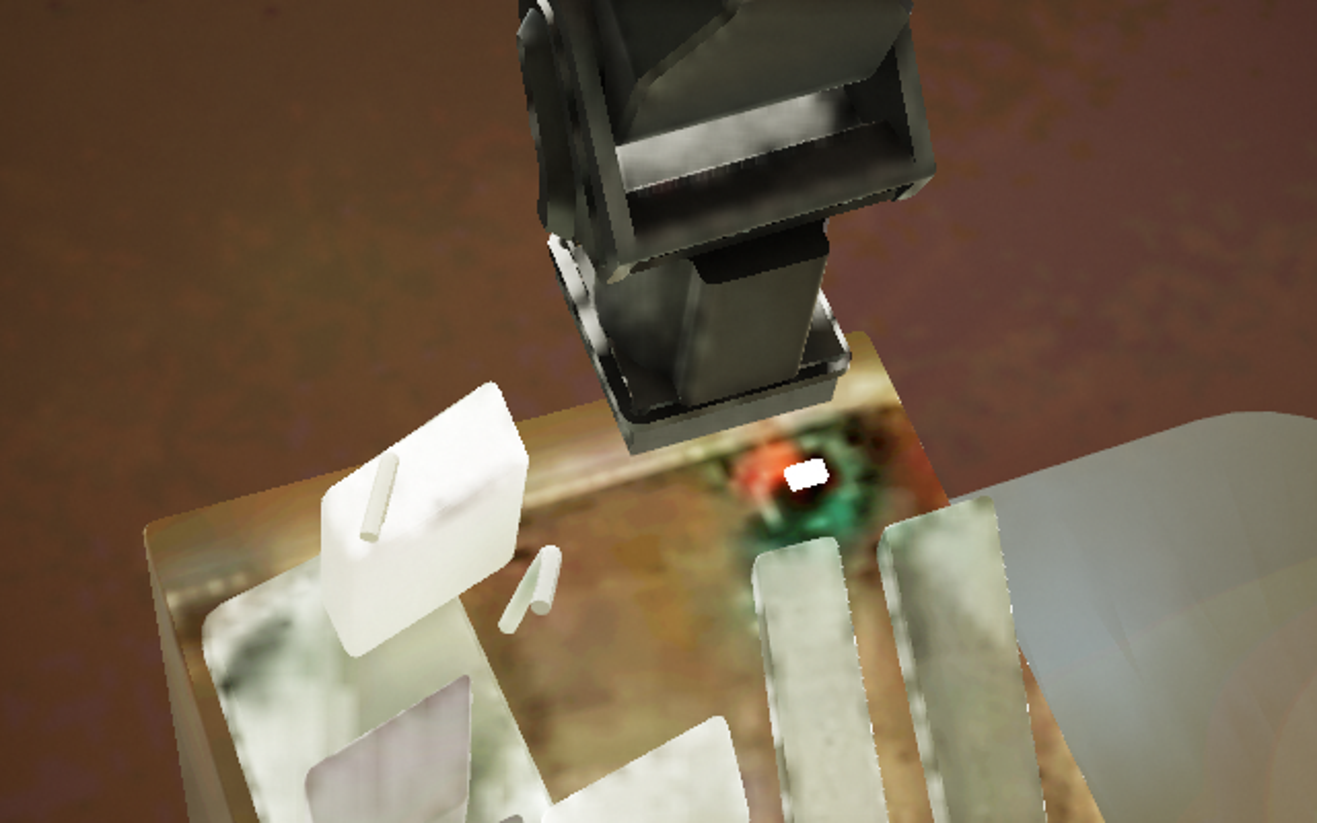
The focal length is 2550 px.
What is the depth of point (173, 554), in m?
0.87
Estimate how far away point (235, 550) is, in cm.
87.5
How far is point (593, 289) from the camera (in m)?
0.68
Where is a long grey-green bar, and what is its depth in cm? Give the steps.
Location: (962, 653)
Endpoints: (903, 677), (1020, 658)
Size in the image = √((1020 − 903)² + (677 − 658)²) = 119 px
Real size ≈ 4.0 cm
Distance = focal length × real size ÷ size in the image = 2550 × 4.0 ÷ 119 = 85.7 cm
